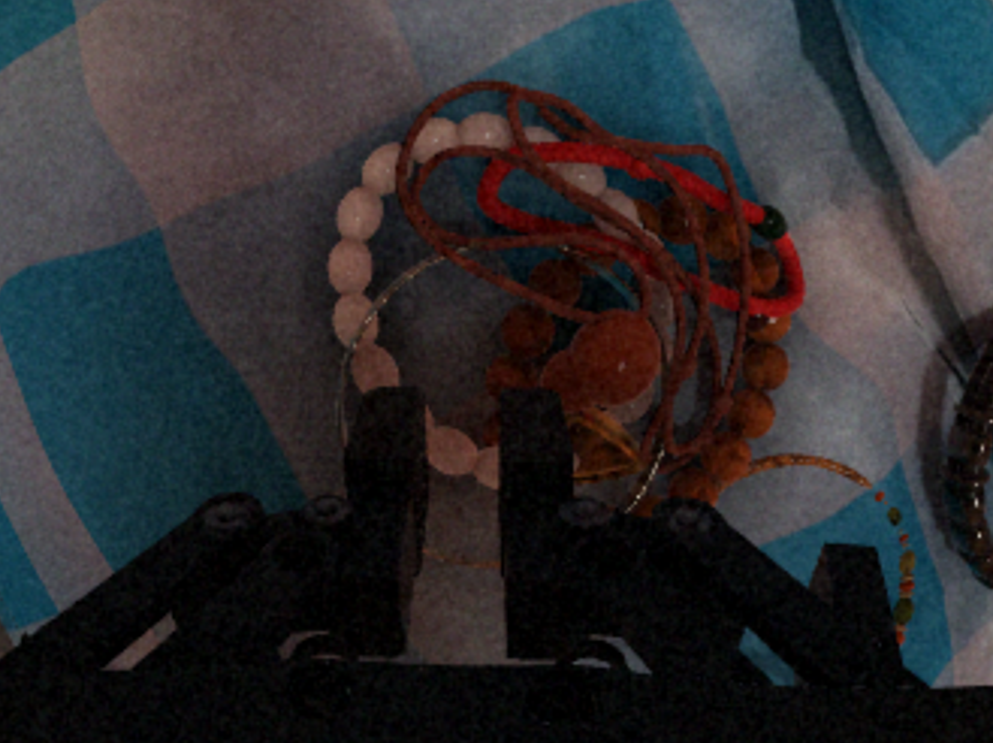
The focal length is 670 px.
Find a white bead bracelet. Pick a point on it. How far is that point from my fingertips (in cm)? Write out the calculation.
Where the fingertips would meet: pixel (463, 445), depth ~ 9.1 cm
White bead bracelet: pixel (354, 231), depth ~ 11.8 cm
Forward = object depth - fingertip depth = 11.8 - 9.1 = 2.7 cm
Right of the fingertips ~ -2.0 cm
Down from the fingertips ~ -3.2 cm
Straight-line distance = sqrt(forward**2 + right**2 + down**2) = sqrt(2.7**2 + (-2.0)**2 + (-3.2)**2) = 4.6 cm
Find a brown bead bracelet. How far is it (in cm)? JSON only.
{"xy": [762, 373], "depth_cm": 12.5}
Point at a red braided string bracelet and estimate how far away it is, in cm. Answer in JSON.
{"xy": [777, 228], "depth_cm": 12.5}
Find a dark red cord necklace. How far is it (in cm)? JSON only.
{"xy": [620, 348], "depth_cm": 10.1}
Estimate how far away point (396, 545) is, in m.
0.063
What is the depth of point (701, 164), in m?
0.136
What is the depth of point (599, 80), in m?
0.123
